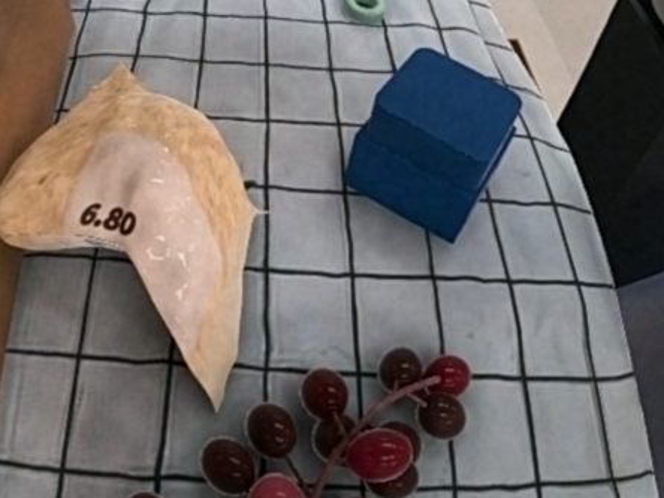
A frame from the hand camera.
Let me know the depth of the blue toy block at pixel (450,142).
(A) 13.5 cm
(B) 54.2 cm
(C) 108.7 cm
(D) 27.1 cm
D
how about the dark red grapes at pixel (391,474), is it farther than 9 cm from the camera
(A) Yes
(B) No
A
Next: the spot at (180,329) or the spot at (422,135), which is closer to the camera?
(A) the spot at (422,135)
(B) the spot at (180,329)
B
Let me know the depth of the spot at (207,165).
(A) 250.7 cm
(B) 54.9 cm
(C) 25.7 cm
(D) 117.3 cm
C
Which sits closer to the camera, the spot at (639,168) or the spot at (193,130), in this frame?
(A) the spot at (639,168)
(B) the spot at (193,130)
B
Quick sanity check: the packaged snack at pixel (72,172) more than 11 cm out from the camera?
(A) No
(B) Yes
B
the depth at the spot at (18,9)?
(A) 26.6 cm
(B) 17.1 cm
A
need distance the packaged snack at pixel (72,172) to the dark red grapes at pixel (391,474)
(A) 7.6 cm
(B) 1.6 cm
(C) 3.5 cm
(D) 16.5 cm
D
